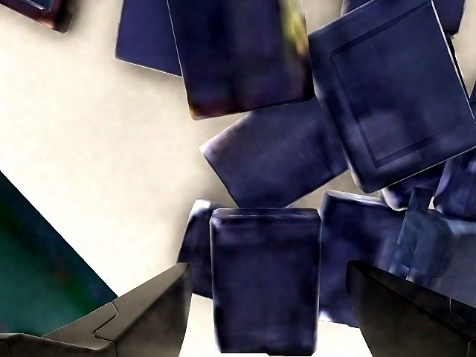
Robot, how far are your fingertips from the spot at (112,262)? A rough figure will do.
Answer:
~7 centimetres
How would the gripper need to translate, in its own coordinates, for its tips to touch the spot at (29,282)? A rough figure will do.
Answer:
10 centimetres to the left, 2 centimetres down and 3 centimetres forward
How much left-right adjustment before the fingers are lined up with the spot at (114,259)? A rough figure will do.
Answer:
6 centimetres to the left
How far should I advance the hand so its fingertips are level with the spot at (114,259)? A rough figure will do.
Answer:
~2 centimetres
